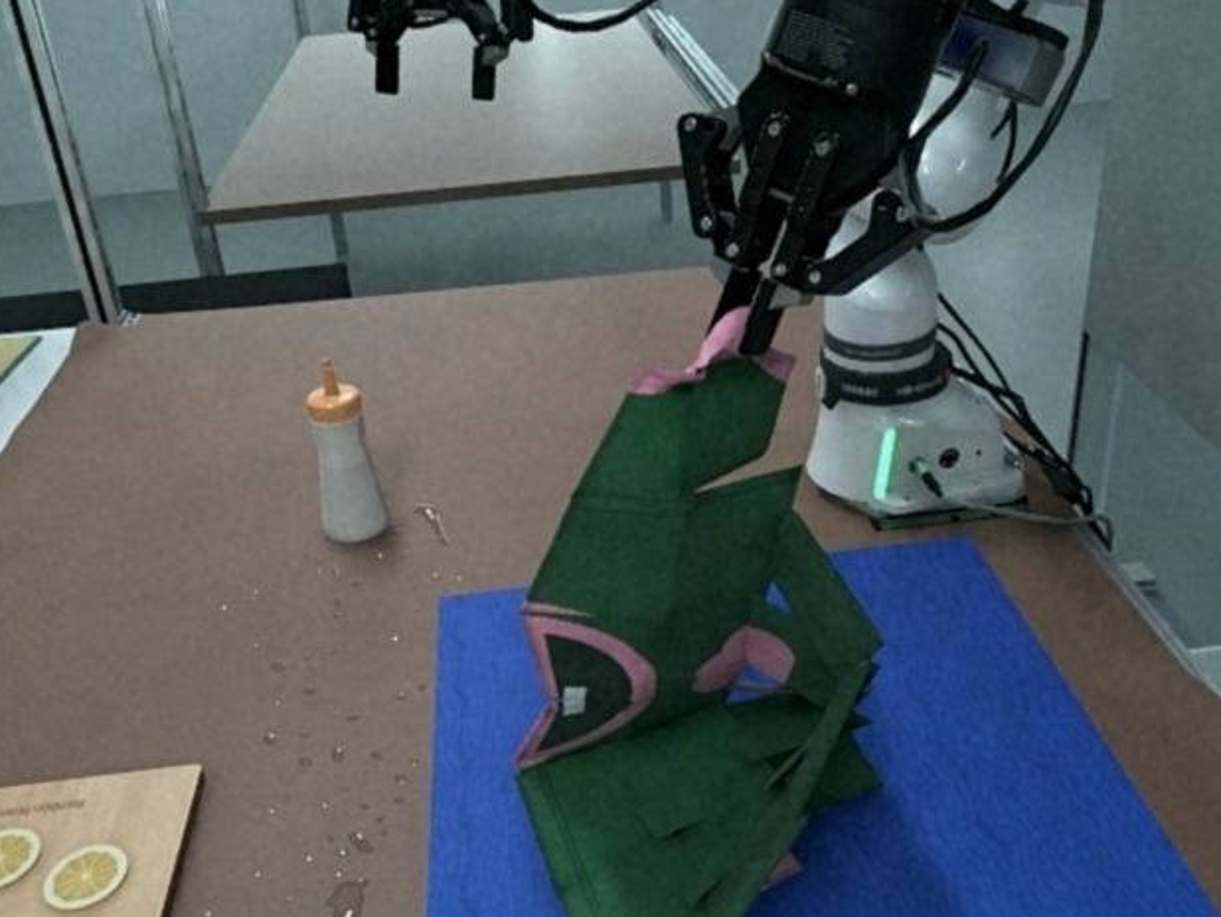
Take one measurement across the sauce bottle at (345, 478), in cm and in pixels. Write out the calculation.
Real span ~ 5.9 cm
Edges: (320, 483), (377, 472)
Apparent span = sqrt((377 - 320)**2 + (483 - 472)**2) = 58 px
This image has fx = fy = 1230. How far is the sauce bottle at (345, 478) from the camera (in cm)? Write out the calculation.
Distance = focal length * real span / apparent span = 1230 * 5.9 / 58 = 125.1 cm
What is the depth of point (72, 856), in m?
0.90
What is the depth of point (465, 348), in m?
1.70
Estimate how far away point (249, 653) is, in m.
1.13
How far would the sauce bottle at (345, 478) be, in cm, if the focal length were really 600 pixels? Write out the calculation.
Distance = focal length * real span / apparent span = 600 * 5.9 / 58 = 61.0 cm
